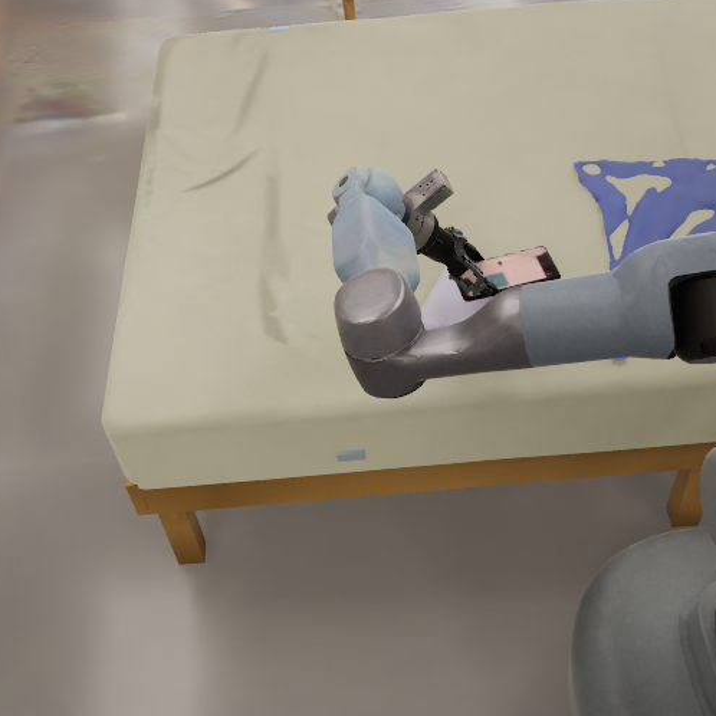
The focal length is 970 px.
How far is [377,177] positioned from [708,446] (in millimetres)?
746

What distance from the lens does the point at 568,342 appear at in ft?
3.180

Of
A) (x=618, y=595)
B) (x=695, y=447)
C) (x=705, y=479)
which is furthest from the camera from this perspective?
(x=695, y=447)

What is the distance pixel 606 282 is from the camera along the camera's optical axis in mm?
960

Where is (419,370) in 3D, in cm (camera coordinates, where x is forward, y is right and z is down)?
(103.2, 6.5, 1.3)

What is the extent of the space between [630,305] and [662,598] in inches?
28.63

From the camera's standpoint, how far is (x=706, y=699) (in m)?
1.374

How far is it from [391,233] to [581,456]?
0.617 metres

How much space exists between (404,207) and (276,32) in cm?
104.3

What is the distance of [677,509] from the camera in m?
1.820

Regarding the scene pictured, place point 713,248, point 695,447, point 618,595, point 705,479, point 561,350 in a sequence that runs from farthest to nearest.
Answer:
point 695,447
point 618,595
point 705,479
point 561,350
point 713,248

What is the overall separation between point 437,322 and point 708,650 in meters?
0.635

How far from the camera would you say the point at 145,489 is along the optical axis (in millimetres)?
1636

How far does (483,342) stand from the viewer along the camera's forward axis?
999 mm

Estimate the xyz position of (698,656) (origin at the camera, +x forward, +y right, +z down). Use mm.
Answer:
(1399, 489, 429)

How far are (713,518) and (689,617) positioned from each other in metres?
0.274

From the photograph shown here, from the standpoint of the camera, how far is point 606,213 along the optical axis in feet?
5.715

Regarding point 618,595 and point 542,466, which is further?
point 542,466

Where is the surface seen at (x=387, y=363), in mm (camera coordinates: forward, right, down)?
(1035, 31, 5)

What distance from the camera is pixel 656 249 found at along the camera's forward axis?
0.937 meters

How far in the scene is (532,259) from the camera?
158.1 cm

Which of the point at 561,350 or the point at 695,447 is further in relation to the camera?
the point at 695,447

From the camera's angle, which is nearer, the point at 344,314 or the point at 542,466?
the point at 344,314
